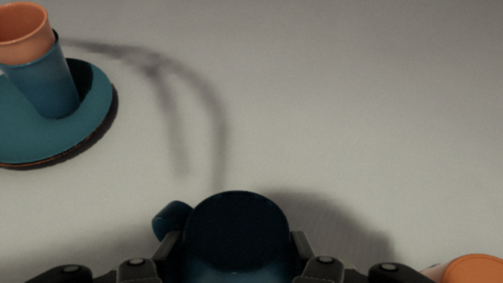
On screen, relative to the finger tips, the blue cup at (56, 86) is higher.
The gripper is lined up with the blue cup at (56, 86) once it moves 5in to the left and 3in up.
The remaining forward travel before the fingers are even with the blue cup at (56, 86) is 3in.
